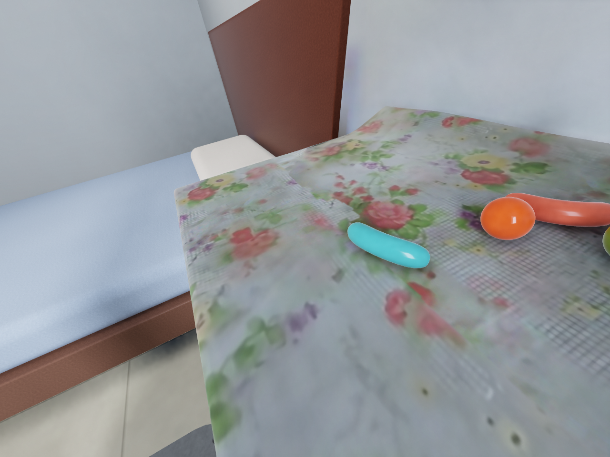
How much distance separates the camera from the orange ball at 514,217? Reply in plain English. Roughly 7.1 in from the viewpoint.
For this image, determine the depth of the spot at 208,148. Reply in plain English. About 51.8 in from the camera.
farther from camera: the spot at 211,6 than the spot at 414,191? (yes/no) Yes.
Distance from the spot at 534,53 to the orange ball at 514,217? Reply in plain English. 10.9 in
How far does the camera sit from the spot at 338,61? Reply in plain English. Around 21.5 in.
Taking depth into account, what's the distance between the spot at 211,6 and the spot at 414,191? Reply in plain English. roughly 71.2 in
